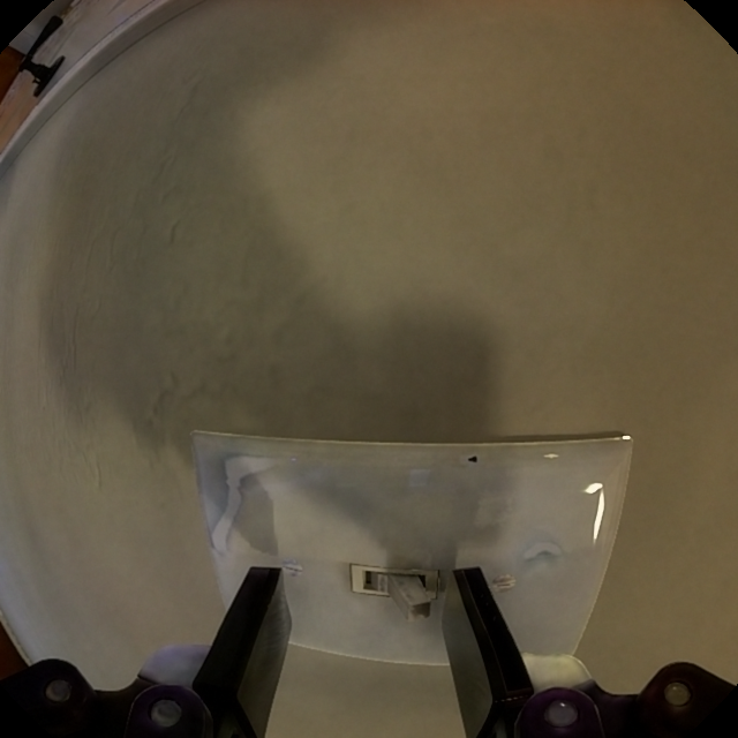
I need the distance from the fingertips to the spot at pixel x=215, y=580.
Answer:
2.8 inches
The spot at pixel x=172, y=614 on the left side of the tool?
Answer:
yes
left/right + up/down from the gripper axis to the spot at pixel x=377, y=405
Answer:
0.1 inches to the right, then 1.8 inches up
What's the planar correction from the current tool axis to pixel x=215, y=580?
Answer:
2.3 inches to the left, then 1.0 inches down
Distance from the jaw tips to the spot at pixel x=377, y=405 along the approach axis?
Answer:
0.8 inches
